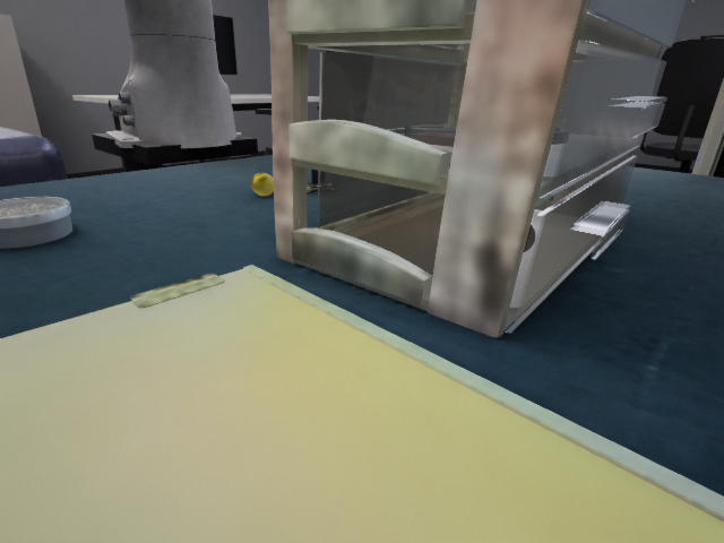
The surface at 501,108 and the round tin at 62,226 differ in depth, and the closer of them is the surface at 501,108.
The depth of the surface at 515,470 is 123 mm.
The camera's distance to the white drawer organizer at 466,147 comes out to 178 mm.
